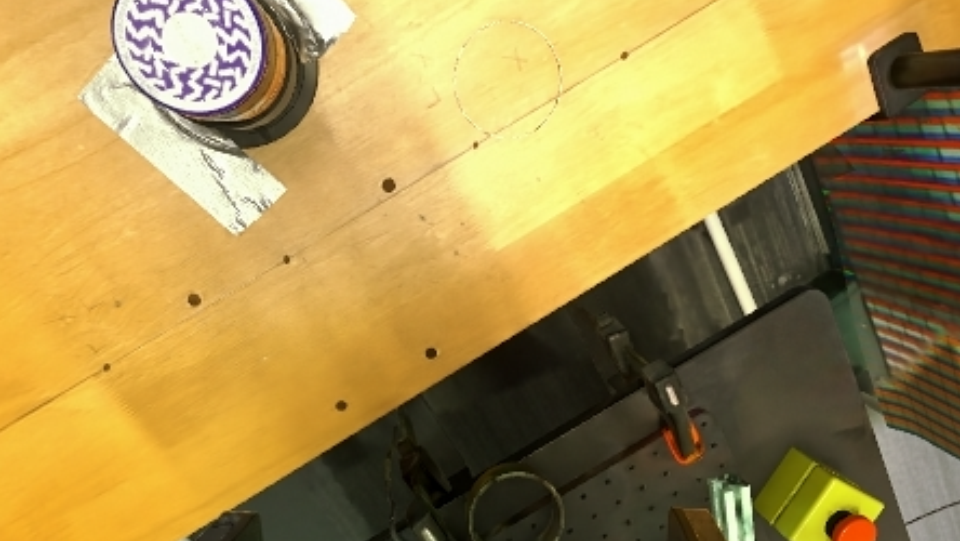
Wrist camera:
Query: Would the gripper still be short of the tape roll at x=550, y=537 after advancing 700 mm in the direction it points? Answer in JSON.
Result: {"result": false}
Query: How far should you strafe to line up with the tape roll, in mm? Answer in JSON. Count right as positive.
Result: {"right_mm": 55}
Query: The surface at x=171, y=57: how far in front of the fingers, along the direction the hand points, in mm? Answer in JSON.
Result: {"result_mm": 182}
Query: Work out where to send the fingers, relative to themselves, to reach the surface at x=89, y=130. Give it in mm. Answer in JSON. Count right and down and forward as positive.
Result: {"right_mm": -252, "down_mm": -114, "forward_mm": 298}
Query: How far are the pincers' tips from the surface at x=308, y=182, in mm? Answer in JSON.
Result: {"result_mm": 363}
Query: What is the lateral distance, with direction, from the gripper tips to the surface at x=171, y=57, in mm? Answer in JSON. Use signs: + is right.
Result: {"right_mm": -142}
